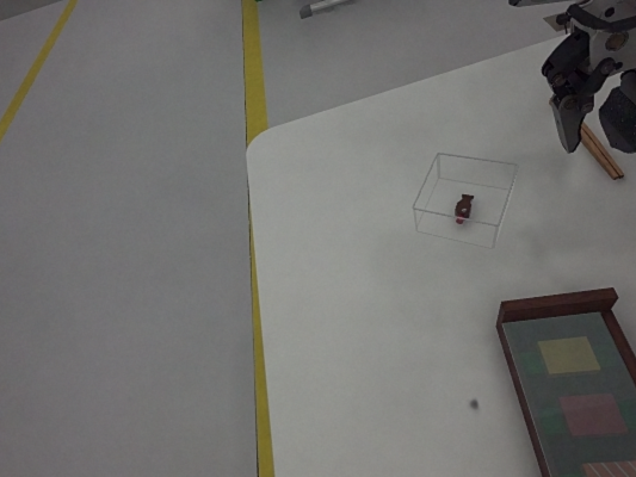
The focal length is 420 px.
the spot at pixel column 43, row 346 vs the clear box at pixel column 454, row 171 closest	The clear box at pixel column 454, row 171
distant one of the spot at pixel column 18, row 361, the chopsticks at pixel column 601, row 155	The spot at pixel column 18, row 361
the spot at pixel column 594, row 181 depth value	47.4 centimeters
distance from camera to the spot at pixel column 574, row 198	46.7 centimeters
the spot at pixel column 174, row 156/the spot at pixel column 329, row 299 farther from lens	The spot at pixel column 174, row 156
